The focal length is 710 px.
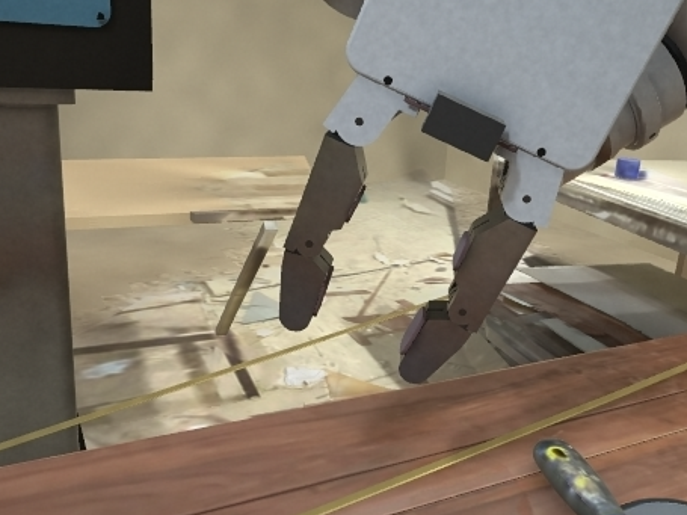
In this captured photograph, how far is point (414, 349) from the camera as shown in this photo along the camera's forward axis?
45.1 centimetres

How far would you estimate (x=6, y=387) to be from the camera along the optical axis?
704 mm

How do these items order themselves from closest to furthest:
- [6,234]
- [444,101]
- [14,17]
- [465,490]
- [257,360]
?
[444,101]
[465,490]
[14,17]
[6,234]
[257,360]

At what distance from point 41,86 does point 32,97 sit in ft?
0.044

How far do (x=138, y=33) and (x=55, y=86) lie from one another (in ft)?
0.281

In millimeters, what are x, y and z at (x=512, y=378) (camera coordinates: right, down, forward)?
(171, 122, 710)

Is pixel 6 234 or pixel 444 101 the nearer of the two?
pixel 444 101

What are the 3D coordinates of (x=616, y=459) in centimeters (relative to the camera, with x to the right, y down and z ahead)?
(22.6, 16.7, 57.6)

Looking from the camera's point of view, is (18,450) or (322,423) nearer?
(322,423)

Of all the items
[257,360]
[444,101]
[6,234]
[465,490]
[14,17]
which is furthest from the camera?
[257,360]

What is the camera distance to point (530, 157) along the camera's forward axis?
1.317 ft

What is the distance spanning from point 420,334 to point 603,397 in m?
0.317

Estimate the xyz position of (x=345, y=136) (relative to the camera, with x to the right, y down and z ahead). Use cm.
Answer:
(0.1, -7.0, 41.2)

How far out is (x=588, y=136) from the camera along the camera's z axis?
391mm

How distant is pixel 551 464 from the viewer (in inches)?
20.97

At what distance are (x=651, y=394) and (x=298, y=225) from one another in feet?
1.467

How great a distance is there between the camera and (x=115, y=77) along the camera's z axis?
64.5cm

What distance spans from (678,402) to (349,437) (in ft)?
1.090

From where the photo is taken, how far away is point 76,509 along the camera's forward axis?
490 millimetres

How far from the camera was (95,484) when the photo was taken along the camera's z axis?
20.38 inches

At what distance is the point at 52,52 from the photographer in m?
0.617

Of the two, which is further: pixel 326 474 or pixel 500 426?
pixel 500 426

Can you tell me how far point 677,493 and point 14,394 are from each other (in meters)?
0.606
